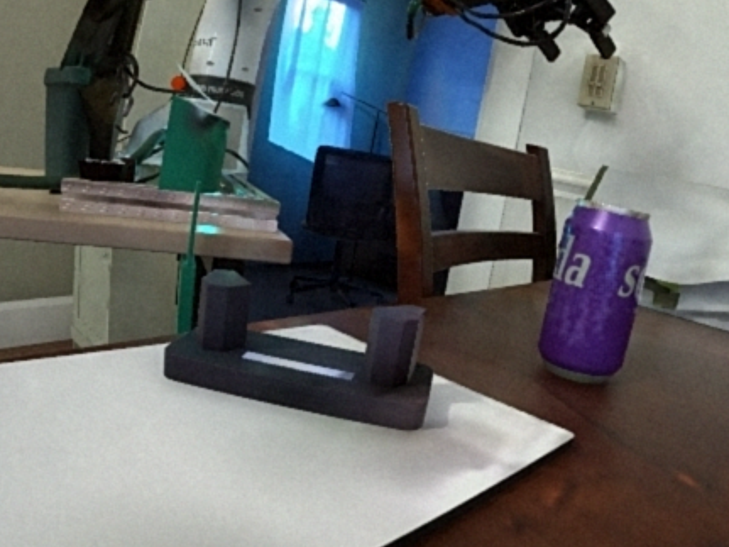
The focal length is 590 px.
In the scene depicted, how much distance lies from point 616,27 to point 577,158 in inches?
11.52

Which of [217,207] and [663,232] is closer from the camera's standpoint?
[217,207]

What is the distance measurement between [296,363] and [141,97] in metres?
1.753

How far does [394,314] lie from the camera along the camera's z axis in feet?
0.929

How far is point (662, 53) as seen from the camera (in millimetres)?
999

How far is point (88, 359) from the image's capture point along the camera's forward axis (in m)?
0.288

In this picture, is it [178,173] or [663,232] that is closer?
[178,173]

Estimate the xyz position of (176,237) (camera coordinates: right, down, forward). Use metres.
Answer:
(-0.210, -0.040, 0.634)

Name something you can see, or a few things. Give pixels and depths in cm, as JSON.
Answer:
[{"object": "wooden chair", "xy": [422, 165], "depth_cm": 62.9}, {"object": "white flat board", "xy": [168, 505], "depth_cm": 18.3}, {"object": "light switch", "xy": [606, 99], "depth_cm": 103.7}, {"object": "purple can", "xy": [574, 322], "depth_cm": 37.9}]

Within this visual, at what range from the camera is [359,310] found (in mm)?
497

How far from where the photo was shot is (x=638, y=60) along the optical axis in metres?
1.032

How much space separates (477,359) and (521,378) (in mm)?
39

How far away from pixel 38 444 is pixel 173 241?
45.2 centimetres

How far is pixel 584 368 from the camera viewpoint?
1.244 ft

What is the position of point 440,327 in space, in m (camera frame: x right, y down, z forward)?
(0.063, 0.045, 0.482)

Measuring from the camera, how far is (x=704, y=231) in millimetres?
741

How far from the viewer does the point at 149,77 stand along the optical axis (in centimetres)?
177.6
